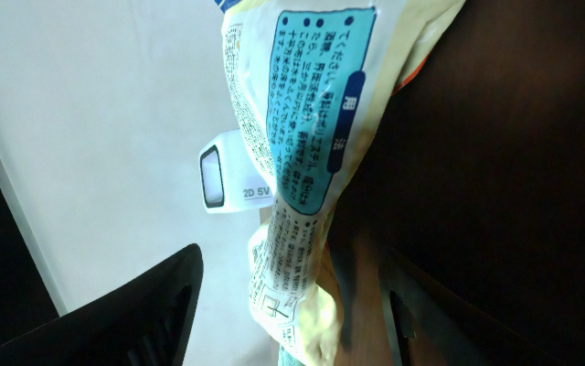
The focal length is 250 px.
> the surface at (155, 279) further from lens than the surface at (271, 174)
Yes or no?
No.
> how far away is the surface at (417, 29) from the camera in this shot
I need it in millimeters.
61
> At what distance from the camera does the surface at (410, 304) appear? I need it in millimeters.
67
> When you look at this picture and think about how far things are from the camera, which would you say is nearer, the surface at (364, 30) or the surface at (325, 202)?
surface at (364, 30)
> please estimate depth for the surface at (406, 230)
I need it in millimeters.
92
